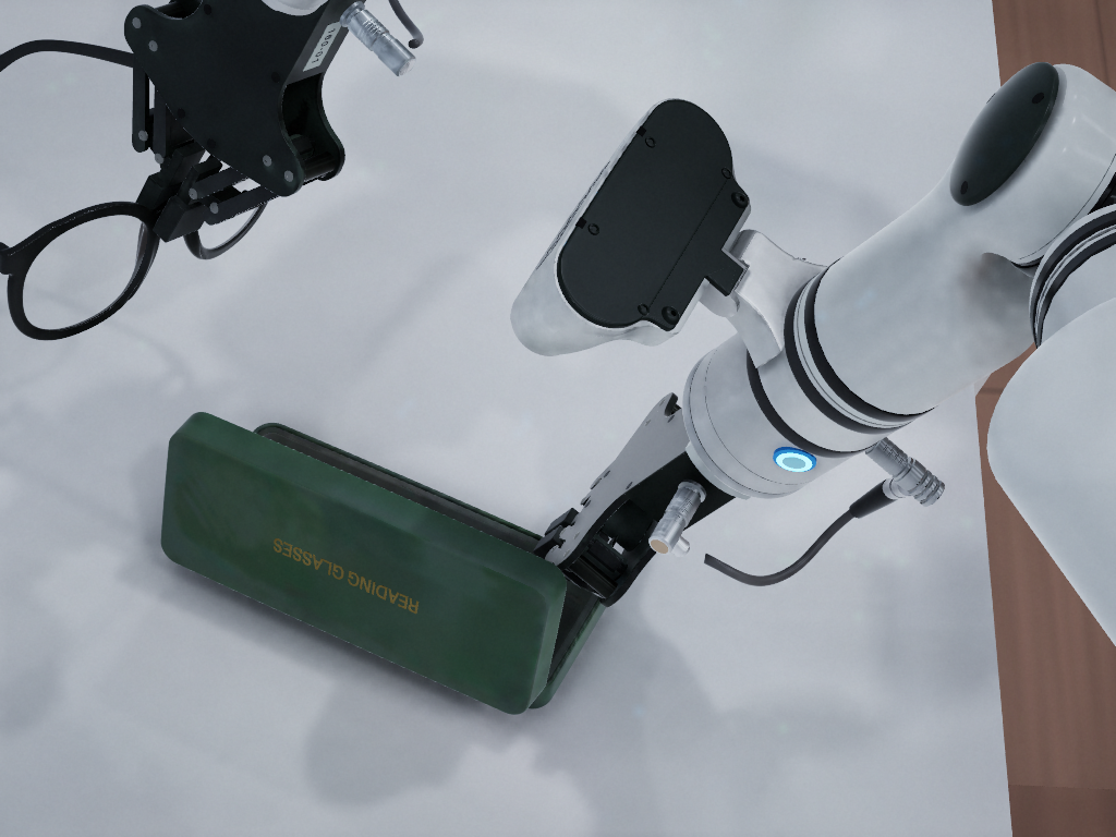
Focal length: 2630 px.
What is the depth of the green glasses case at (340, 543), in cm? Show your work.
Real span: about 17.3 cm
Endpoints: (166, 465), (580, 650)
Span in pixels = sqrt((580 - 166)^2 + (650 - 465)^2) = 453 px
Depth = focal length * real span / span in pixels = 2630 * 17.3 / 453 = 100.4 cm
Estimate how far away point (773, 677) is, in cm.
102.4
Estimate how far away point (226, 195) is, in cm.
94.6
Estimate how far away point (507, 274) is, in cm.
114.7
